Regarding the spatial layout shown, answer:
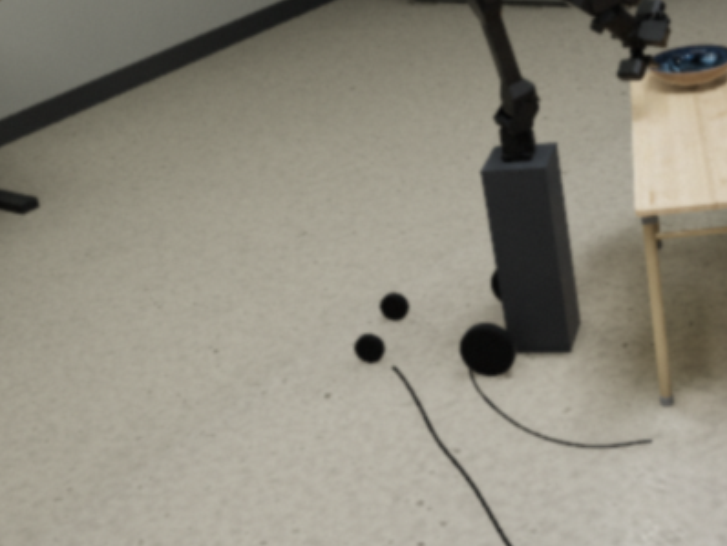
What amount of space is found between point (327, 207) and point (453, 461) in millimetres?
1494

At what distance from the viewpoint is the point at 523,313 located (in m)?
2.85

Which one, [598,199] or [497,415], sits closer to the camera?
[497,415]

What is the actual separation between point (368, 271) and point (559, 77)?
152.7cm

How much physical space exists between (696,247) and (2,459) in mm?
1736

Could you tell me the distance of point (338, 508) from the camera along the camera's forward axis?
2510 millimetres

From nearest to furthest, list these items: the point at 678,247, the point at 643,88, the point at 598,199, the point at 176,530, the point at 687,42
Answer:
the point at 176,530, the point at 643,88, the point at 678,247, the point at 598,199, the point at 687,42

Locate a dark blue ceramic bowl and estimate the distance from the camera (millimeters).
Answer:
(715, 57), 3018 millimeters

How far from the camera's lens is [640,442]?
250.5cm

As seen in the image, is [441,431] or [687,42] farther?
[687,42]

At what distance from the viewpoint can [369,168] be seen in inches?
163.10

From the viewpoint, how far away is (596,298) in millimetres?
3074

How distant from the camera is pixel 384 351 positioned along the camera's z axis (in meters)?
2.98

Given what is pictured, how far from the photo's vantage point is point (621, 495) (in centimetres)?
237.4

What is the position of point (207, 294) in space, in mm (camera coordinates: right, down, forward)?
(-421, 59, 3509)

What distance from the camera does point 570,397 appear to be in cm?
270.7

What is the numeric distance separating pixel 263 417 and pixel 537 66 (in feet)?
7.75

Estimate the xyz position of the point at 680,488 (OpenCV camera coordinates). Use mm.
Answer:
(582, 396, 2359)
